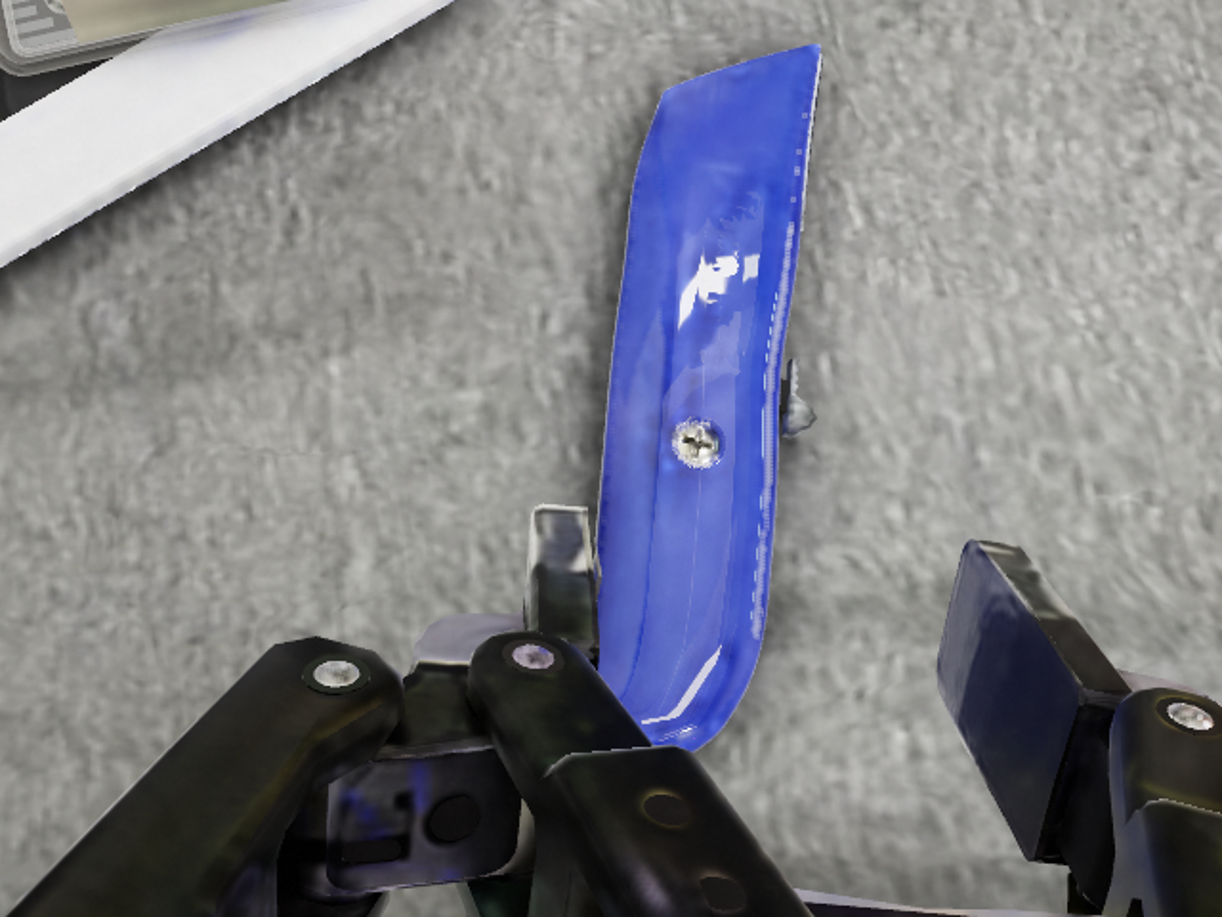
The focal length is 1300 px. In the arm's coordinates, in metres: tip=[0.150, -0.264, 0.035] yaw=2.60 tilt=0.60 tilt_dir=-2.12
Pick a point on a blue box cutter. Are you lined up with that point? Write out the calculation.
Blue box cutter: at (657, 543)
Going straight down, the gripper lands at: (701, 625)
Error right in the picture ≈ -0.008 m
Error up in the picture ≈ 0.013 m
Picture right, in the arm's axes = (cos(yaw), sin(yaw)) = (cos(2.60), sin(2.60)) = (-0.857, 0.516)
Picture up, in the arm's axes = (-sin(yaw), cos(yaw)) = (-0.516, -0.857)
Move = error right × picture right + error up × picture up = -0.008 × (-0.857, 0.516) + 0.013 × (-0.516, -0.857) = (0.000, -0.015) m
Target = tip + move = (0.150, -0.264) + (0.000, -0.015) = (0.150, -0.279) m
Length of the move = √(0.000² + (-0.015)²) = 0.015 m
Lined up (within 0.02 m)? 0.015 < 0.02, so yes
